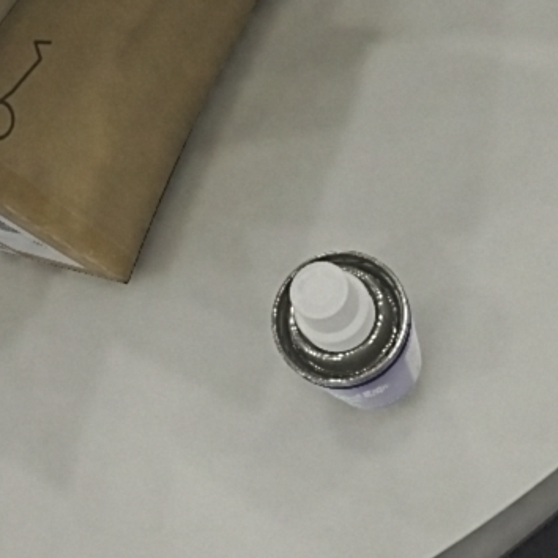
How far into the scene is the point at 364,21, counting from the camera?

32.3 centimetres

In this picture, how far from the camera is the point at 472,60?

28.4 centimetres

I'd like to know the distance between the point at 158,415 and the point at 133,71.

19.7 centimetres

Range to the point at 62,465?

27.7 centimetres

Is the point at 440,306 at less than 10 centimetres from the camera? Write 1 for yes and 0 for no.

0

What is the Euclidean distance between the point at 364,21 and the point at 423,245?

18.3 centimetres

